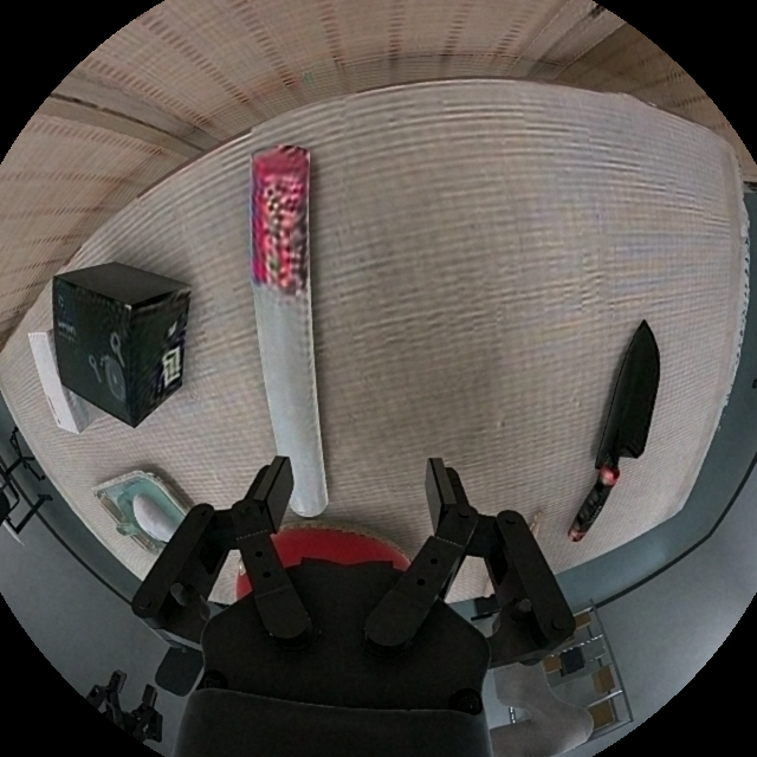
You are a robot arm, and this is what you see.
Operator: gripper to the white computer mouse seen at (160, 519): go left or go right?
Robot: left
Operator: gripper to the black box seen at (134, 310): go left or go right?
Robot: left
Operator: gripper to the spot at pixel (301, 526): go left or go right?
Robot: left
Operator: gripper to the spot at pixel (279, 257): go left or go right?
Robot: left
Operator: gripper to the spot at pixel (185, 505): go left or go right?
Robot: left
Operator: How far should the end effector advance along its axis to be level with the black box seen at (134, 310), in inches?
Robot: 1.0
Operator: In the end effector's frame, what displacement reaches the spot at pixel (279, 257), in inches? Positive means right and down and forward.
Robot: [-2.0, -4.4, 2.2]
